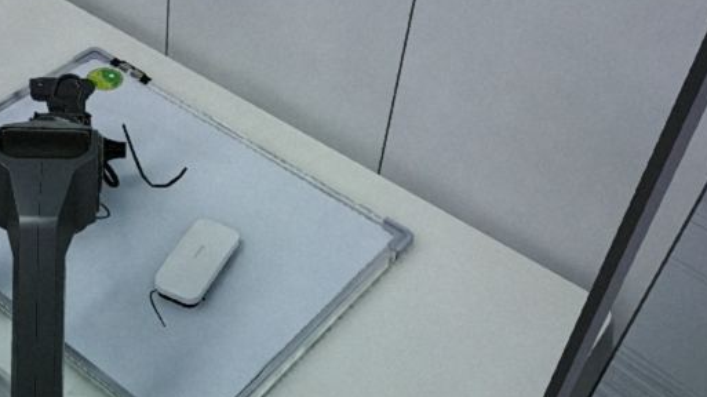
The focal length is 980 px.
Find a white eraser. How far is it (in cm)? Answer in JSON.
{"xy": [188, 257], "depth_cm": 119.2}
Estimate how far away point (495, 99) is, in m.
1.236
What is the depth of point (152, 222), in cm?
127.0
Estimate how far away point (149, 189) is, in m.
1.315
